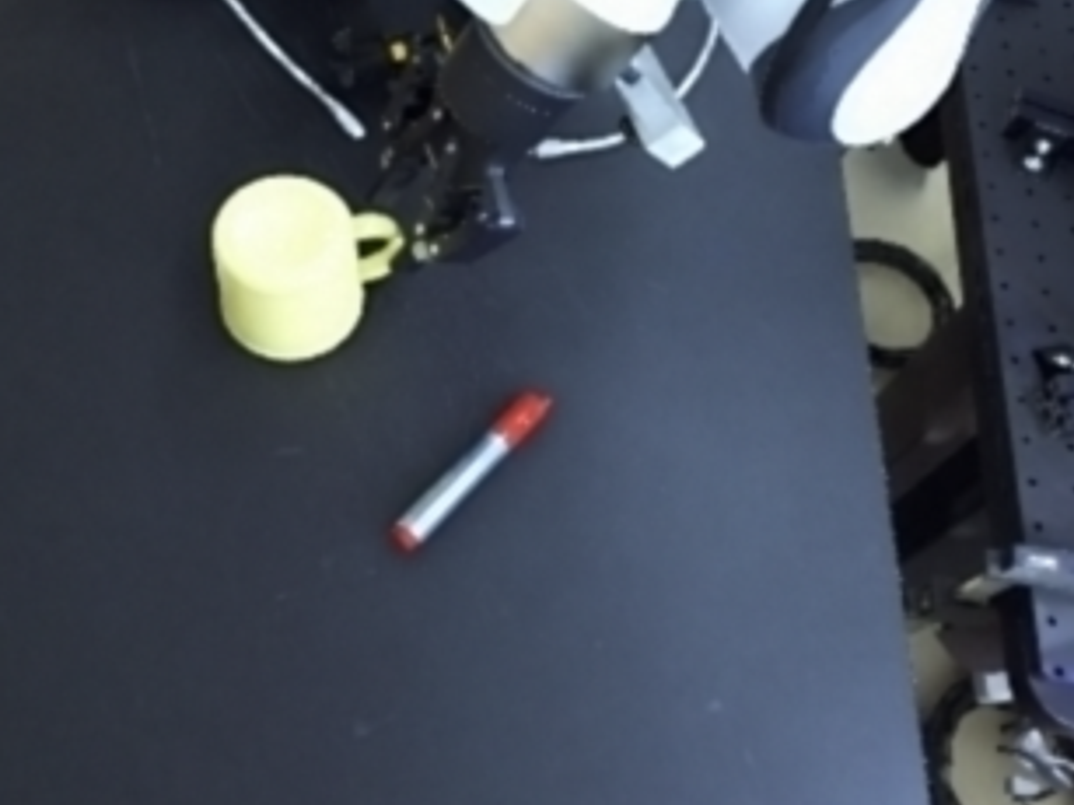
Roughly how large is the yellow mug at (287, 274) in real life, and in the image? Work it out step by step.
True size: about 11.9 cm
Endpoints: (250, 349), (328, 192)
Size in the image = sqrt((328 - 250)^2 + (349 - 192)^2) = 175 px
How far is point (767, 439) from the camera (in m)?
0.70
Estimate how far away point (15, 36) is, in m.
0.84
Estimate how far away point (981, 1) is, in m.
0.48
